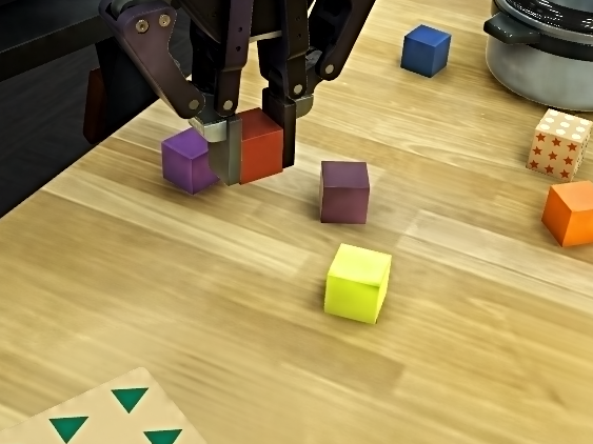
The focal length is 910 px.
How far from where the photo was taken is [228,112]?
0.427 metres

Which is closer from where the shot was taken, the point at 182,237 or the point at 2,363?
the point at 2,363

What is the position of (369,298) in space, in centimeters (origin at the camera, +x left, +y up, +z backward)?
(-3.5, -3.7, -43.9)

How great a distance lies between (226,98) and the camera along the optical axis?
42.3 centimetres

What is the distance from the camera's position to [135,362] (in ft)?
1.385

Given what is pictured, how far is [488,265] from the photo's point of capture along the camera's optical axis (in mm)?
490

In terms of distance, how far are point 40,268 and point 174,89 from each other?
131 mm

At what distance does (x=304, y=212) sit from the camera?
1.707 ft

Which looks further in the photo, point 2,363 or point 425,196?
point 425,196

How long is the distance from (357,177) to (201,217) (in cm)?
8.9

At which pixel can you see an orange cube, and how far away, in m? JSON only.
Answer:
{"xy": [567, 215], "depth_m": 0.495}

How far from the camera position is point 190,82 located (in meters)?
0.426

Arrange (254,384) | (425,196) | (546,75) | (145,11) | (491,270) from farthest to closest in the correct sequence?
(546,75)
(425,196)
(491,270)
(254,384)
(145,11)

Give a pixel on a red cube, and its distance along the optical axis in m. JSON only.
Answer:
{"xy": [258, 143], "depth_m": 0.450}

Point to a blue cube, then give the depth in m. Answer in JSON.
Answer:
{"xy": [428, 47], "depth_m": 0.643}

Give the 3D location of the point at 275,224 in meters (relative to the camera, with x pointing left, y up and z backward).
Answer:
(0.012, -0.001, -0.510)

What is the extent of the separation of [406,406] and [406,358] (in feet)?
0.100

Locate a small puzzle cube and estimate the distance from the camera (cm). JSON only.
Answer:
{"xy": [557, 159], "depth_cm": 55.3}

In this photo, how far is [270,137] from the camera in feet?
1.482

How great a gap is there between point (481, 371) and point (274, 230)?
0.469 ft

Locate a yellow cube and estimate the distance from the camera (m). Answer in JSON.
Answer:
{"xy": [357, 285], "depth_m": 0.437}

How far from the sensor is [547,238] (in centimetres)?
51.1
